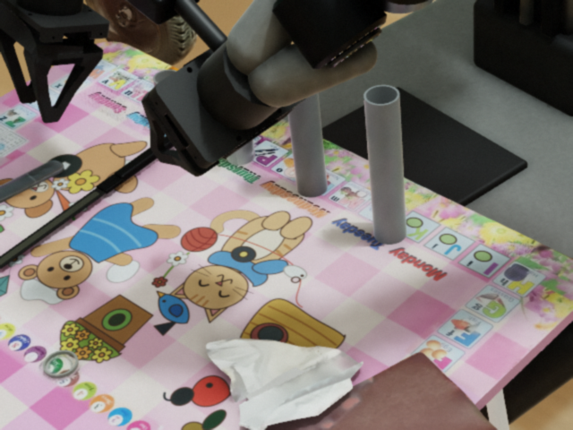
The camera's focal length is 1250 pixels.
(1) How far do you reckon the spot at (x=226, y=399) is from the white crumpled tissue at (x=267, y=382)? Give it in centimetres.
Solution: 3.3
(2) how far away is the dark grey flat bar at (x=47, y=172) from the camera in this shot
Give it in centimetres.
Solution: 115.0
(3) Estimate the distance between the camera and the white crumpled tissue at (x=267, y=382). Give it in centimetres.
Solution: 92.5
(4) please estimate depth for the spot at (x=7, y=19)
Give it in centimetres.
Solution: 107.1
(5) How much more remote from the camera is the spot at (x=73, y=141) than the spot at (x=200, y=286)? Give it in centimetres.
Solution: 17.5
